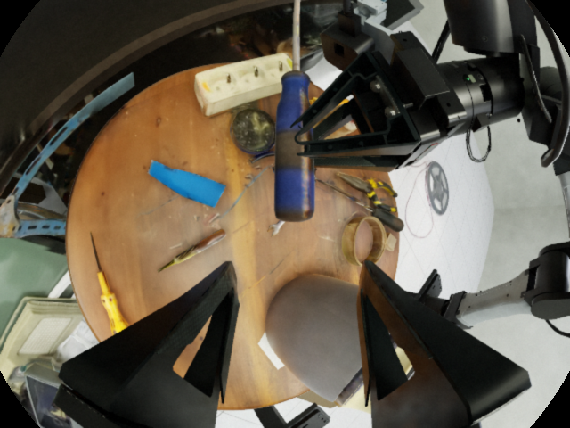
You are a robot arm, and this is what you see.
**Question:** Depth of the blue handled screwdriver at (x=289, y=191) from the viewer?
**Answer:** The camera is 134 millimeters from the blue handled screwdriver at (x=289, y=191).

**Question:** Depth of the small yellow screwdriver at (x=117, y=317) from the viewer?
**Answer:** The camera is 202 millimeters from the small yellow screwdriver at (x=117, y=317).

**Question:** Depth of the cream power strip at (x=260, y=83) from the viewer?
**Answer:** The camera is 273 millimeters from the cream power strip at (x=260, y=83).

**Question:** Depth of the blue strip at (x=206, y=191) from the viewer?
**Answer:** The camera is 271 millimeters from the blue strip at (x=206, y=191).

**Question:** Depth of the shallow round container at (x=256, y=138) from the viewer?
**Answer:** The camera is 300 millimeters from the shallow round container at (x=256, y=138).

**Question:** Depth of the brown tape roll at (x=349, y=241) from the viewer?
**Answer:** The camera is 351 millimeters from the brown tape roll at (x=349, y=241).

